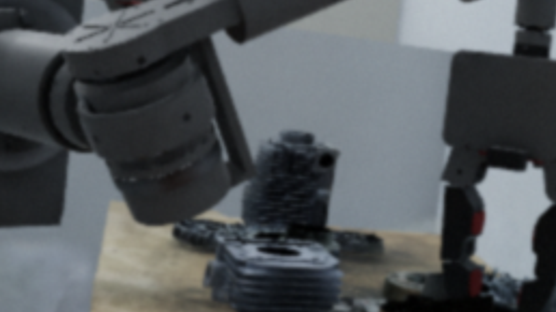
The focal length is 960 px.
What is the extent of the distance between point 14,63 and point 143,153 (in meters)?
0.168

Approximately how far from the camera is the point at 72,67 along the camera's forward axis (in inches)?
28.61

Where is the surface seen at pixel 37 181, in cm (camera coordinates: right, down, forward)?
(-23.4, 2.6, 99.6)

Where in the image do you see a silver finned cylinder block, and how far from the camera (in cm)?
(268, 298), 103.4 cm

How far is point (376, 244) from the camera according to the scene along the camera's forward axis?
62.67 inches

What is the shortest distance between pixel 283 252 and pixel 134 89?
0.437m

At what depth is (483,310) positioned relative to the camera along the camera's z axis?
2.967ft

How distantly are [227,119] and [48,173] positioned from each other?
0.957 ft

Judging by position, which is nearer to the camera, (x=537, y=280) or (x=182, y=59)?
(x=182, y=59)

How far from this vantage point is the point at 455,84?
109.5 cm

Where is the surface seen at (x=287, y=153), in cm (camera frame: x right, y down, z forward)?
(1.7, -0.3, 157.6)

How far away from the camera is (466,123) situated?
1.089 meters

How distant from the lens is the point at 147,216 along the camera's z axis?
77.1 cm

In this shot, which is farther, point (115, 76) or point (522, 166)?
point (522, 166)

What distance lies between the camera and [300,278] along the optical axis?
3.455 ft

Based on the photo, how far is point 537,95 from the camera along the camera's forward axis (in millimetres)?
1040

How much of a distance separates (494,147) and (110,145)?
1.588ft

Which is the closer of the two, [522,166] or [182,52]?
[182,52]
